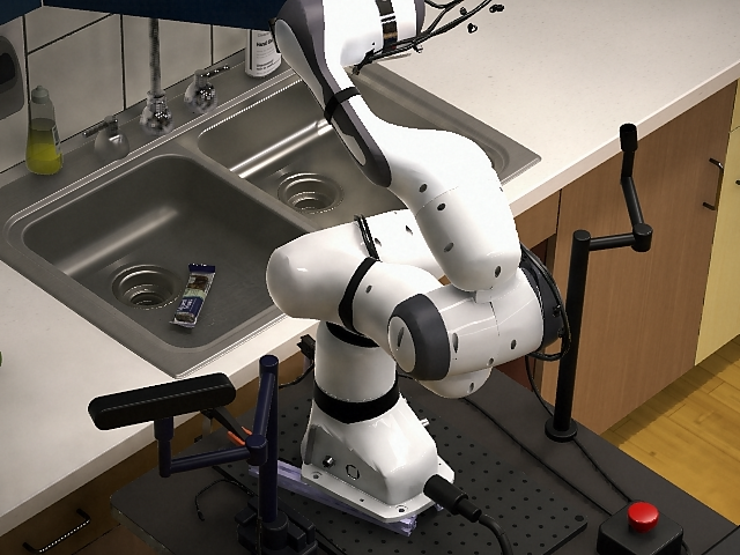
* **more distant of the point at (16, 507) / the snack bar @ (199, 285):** snack bar @ (199, 285)
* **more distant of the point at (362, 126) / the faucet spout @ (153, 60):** faucet spout @ (153, 60)
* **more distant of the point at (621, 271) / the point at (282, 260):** point at (621, 271)
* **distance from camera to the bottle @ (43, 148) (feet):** 13.0
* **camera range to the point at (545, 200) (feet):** 13.6
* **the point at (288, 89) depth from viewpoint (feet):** 13.9
